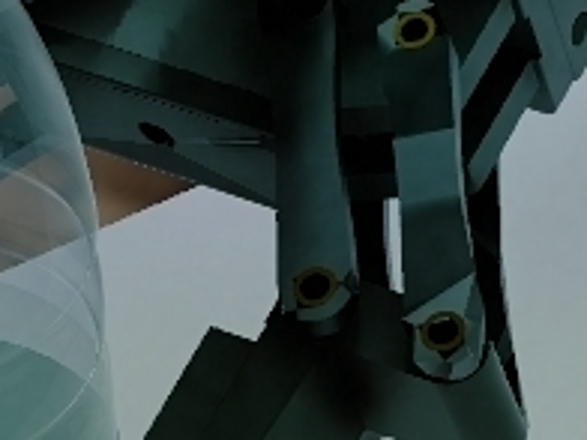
Distance of the spot at pixel column 172, row 73 from the lens?
[1] 18 inches
[2] 8 inches
[3] 4 inches
[1]
In this picture, how far from the camera is the spot at pixel column 82, row 64?
[1] 18 inches
[2] 27 inches
[3] 60 inches
[4] 40 inches
[1]
Range to the spot at pixel column 465, row 318?
[1] 16 inches
[2] 35 inches
[1]
Work out how far the spot at pixel column 303, row 273 is from the spot at pixel column 465, row 318. Roughly is fine.
1 inch
